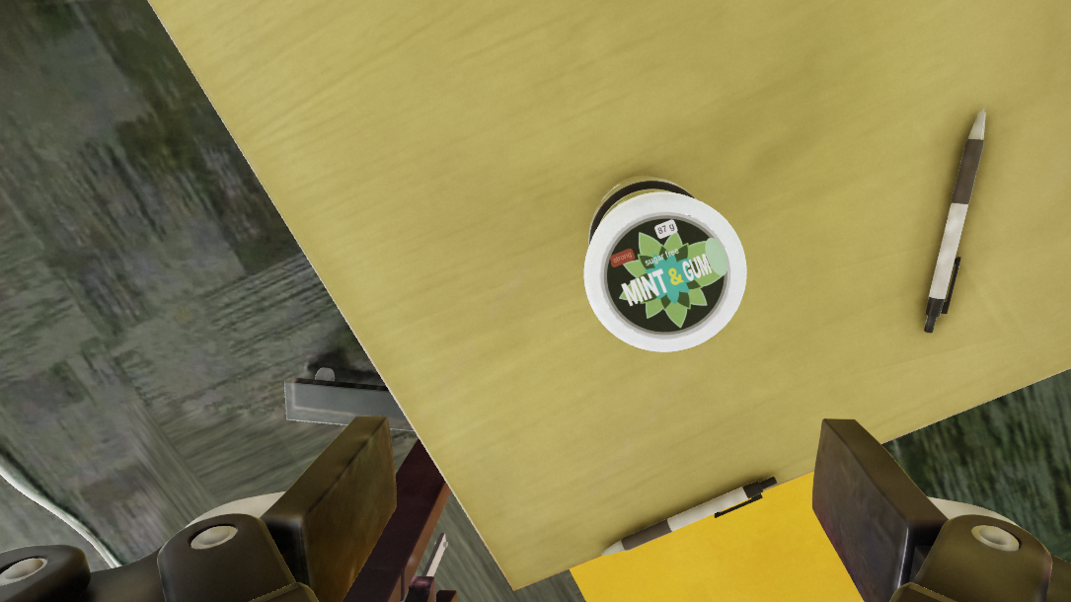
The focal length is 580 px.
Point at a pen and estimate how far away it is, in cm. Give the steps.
Position in the image: (952, 228)
Edge pixels: (931, 333), (985, 107)
Size in the image = √((985 − 931)² + (333 − 107)²) = 232 px
Actual size ≈ 14.1 cm
Distance = focal length × actual size / size in the image = 580 × 14.1 / 232 = 35.2 cm
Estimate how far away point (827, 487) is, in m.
0.113
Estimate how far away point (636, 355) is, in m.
0.398
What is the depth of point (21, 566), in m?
0.067
